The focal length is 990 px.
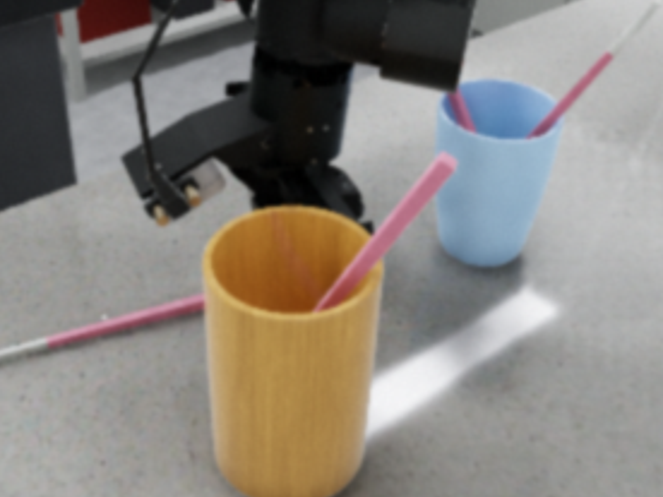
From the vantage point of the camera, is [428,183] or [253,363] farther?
[253,363]

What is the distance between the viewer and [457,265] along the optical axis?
65.8 centimetres

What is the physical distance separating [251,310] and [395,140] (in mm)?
378

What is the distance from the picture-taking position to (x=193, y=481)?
514 millimetres

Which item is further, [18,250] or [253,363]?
[18,250]

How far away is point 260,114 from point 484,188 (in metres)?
0.15

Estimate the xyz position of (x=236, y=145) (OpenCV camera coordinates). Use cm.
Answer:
(-5.1, -5.6, 53.3)

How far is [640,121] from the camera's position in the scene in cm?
81.4

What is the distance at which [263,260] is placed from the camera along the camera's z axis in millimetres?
496

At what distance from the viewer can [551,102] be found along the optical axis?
623mm

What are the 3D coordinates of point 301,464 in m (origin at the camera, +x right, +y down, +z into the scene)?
(-0.014, 0.103, 0.481)

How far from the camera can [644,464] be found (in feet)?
1.75

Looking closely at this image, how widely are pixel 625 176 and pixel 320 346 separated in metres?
0.40

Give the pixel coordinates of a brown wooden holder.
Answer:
(265, 344)

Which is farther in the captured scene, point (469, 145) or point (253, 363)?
point (469, 145)

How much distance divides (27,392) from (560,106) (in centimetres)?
35.0

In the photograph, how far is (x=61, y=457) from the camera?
1.714 ft

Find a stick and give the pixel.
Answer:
(178, 306)

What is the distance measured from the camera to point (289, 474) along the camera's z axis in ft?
1.59
